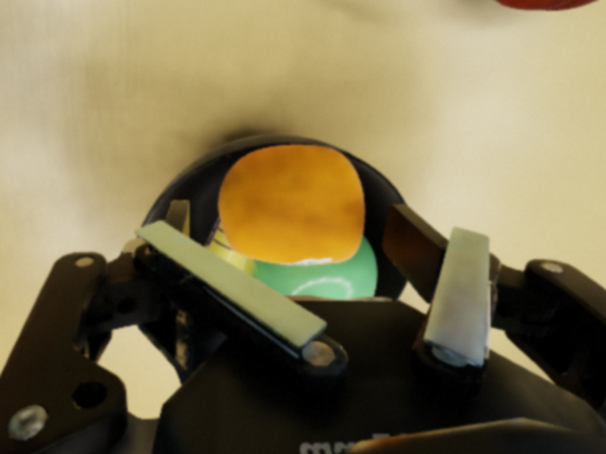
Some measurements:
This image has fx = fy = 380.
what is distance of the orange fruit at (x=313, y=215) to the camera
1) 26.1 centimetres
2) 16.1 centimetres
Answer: 2
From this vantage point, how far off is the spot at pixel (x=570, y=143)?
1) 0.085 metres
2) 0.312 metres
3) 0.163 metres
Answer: 2
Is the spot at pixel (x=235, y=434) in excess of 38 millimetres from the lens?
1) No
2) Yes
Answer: 2
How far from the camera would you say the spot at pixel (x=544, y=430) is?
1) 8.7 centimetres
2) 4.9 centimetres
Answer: 2
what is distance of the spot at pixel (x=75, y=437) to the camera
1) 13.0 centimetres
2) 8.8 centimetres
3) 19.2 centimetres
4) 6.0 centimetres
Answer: 4
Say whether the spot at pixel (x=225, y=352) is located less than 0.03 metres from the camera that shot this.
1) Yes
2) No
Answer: 2
